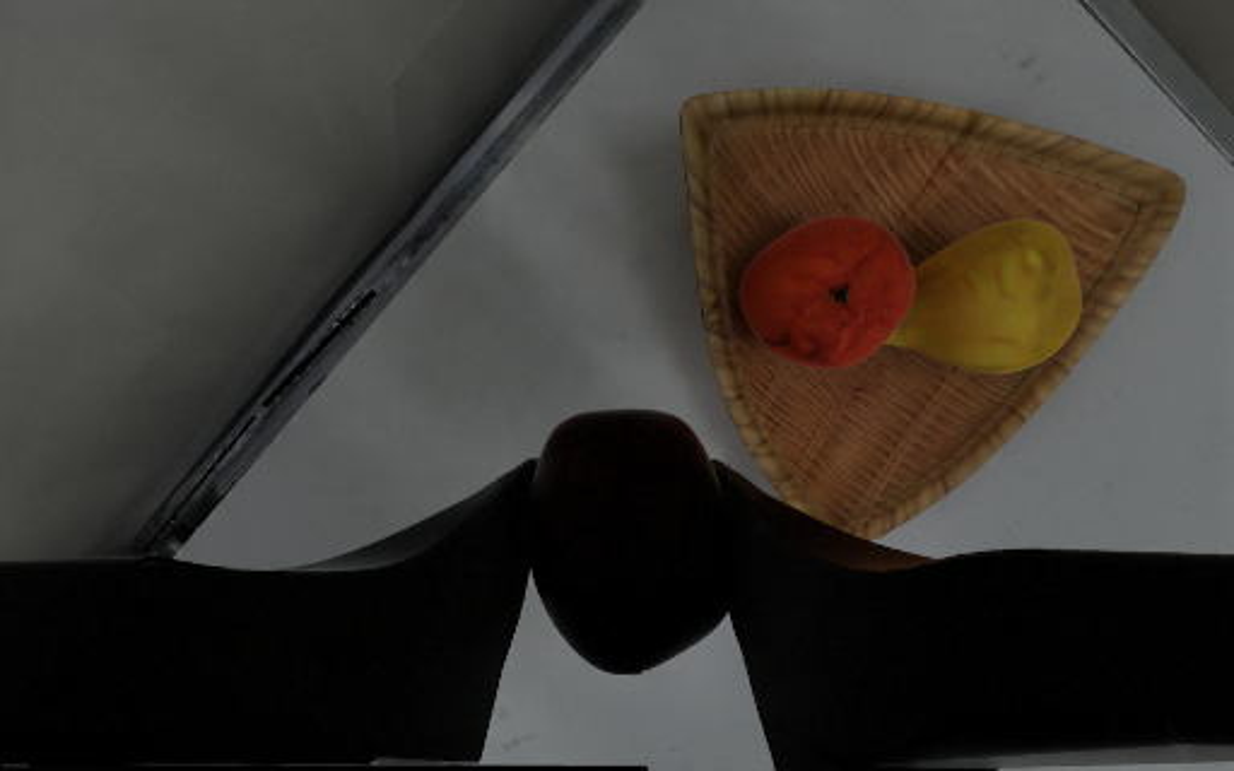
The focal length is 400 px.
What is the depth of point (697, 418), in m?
0.251
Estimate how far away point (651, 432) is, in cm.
10.6
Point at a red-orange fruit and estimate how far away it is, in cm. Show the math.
Position in the image: (803, 309)
Edge pixels: (777, 238), (883, 344)
Apparent span = sqrt((883 - 777)**2 + (344 - 238)**2) = 150 px
True span ~ 6.1 cm
Distance from the camera = focal length * true span / apparent span = 400 * 6.1 / 150 = 16.3 cm
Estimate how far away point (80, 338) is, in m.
0.184
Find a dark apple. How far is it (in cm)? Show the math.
Position in the image: (625, 608)
Edge pixels: (621, 409), (637, 674)
Apparent span = sqrt((637 - 621)**2 + (674 - 409)**2) = 265 px
True span ~ 6.5 cm
Distance from the camera = focal length * true span / apparent span = 400 * 6.5 / 265 = 9.8 cm
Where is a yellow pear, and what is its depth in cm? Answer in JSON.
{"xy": [1027, 273], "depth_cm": 15.3}
